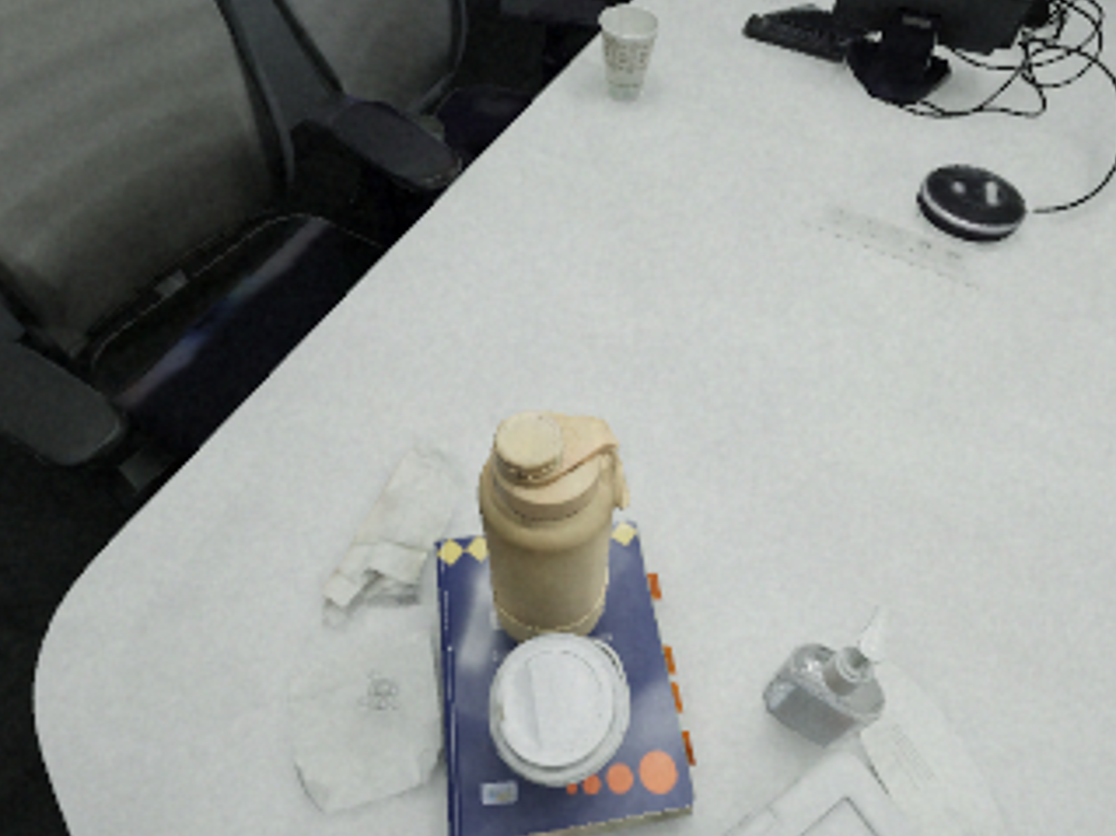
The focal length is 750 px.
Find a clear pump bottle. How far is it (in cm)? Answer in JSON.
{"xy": [837, 711], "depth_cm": 55.3}
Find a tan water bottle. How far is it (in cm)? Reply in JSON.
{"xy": [547, 564], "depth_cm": 48.0}
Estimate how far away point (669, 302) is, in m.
0.918
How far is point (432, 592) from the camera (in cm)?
69.0
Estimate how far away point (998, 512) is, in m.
0.767
